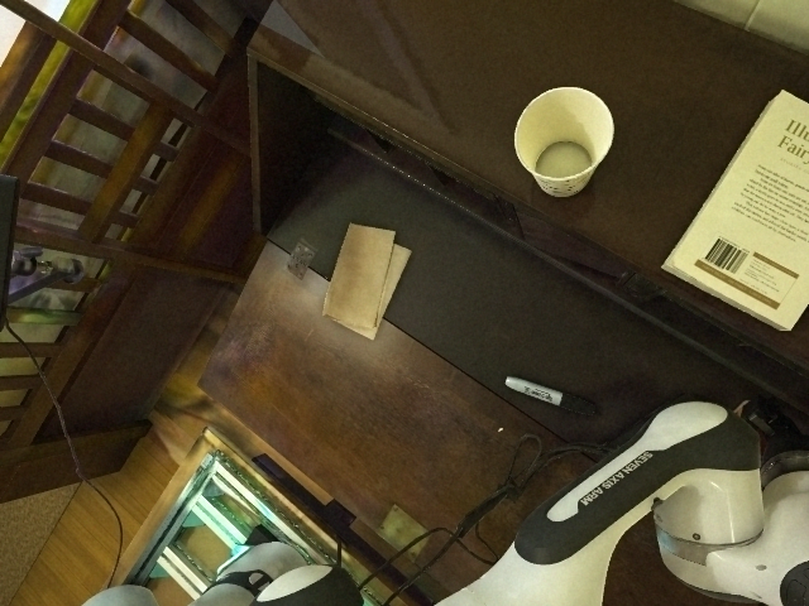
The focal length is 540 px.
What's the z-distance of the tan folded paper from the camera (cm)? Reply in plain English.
In this image, the depth of the tan folded paper is roughly 93.0 centimetres.
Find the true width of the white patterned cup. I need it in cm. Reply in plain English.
The estimated width of the white patterned cup is 8.6 centimetres.
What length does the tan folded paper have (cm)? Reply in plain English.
In real life, the tan folded paper is about 18.1 centimetres long.
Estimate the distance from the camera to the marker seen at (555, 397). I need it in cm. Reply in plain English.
The camera is separated from the marker seen at (555, 397) by 82.0 centimetres.
